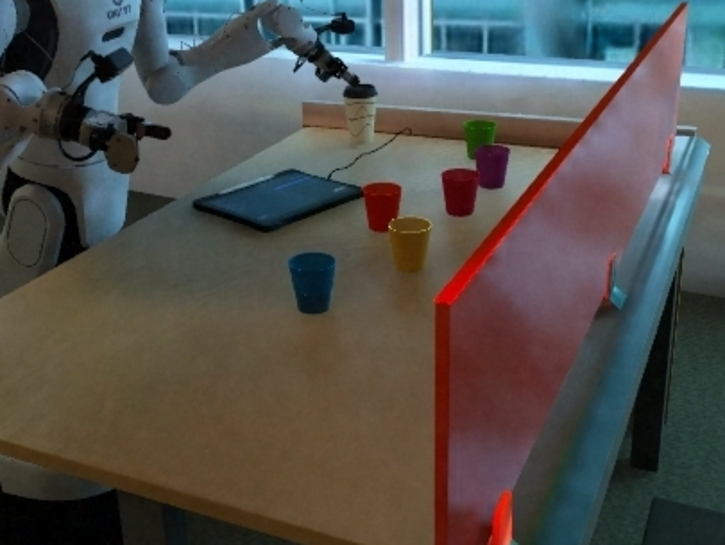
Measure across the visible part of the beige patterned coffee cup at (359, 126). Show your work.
Actual span ~ 12.6 cm
Opposite edges: (359, 99), (359, 145)
Span in pixels = 145 - 99 = 46 px
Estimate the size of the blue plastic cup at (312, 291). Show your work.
Actual span ~ 10.7 cm
Opposite edges: (312, 253), (312, 313)
Span in pixels = 313 - 253 = 60 px
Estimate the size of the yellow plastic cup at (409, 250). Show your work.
Actual span ~ 10.7 cm
Opposite edges: (409, 217), (409, 272)
Span in pixels = 272 - 217 = 55 px
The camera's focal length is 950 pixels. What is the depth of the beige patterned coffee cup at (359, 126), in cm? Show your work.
Distance = focal length * actual span / span in pixels = 950 * 12.6 / 46 = 260.2 cm
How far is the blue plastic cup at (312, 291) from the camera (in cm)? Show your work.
Distance = focal length * actual span / span in pixels = 950 * 10.7 / 60 = 169.4 cm
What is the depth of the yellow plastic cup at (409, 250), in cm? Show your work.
Distance = focal length * actual span / span in pixels = 950 * 10.7 / 55 = 184.8 cm
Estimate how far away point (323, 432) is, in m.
1.255
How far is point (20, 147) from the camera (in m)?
1.516
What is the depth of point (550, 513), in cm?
100.5
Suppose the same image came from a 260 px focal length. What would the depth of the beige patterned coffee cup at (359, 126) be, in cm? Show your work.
Distance = focal length * actual span / span in pixels = 260 * 12.6 / 46 = 71.2 cm
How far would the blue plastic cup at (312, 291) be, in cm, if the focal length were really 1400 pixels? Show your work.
Distance = focal length * actual span / span in pixels = 1400 * 10.7 / 60 = 249.7 cm
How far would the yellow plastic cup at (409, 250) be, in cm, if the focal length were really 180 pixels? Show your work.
Distance = focal length * actual span / span in pixels = 180 * 10.7 / 55 = 35.0 cm
